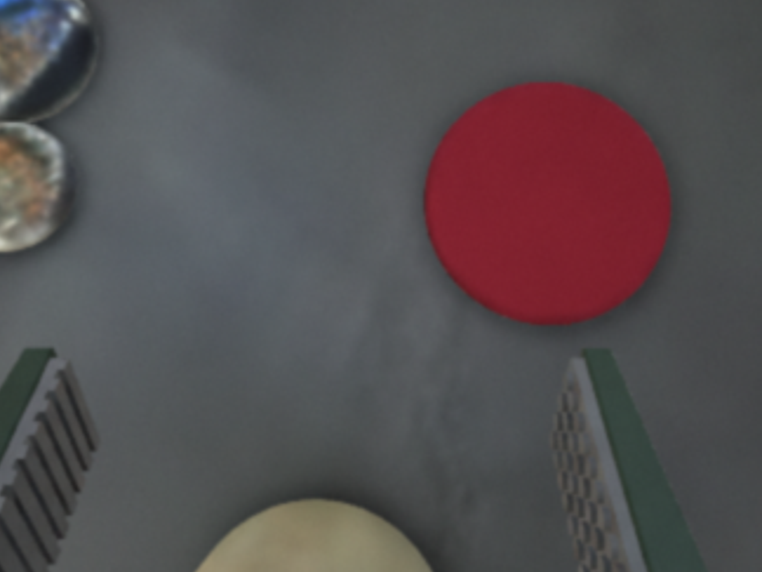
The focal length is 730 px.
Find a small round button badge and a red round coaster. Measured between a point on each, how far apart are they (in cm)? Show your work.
Small round button badge: pixel (34, 50), depth: about 26.9 cm
Red round coaster: pixel (593, 215), depth: about 25.9 cm
Gap across the image: about 21.3 cm
Depth gap = 26.9 - 25.9 = 1.0 cm
Distance = sqrt(gap across the image^2 + depth gap^2) = sqrt(21.3^2 + 1.0^2) = 21.3 cm
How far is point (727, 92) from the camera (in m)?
0.269
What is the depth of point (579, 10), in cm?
27.5
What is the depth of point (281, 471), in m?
0.252
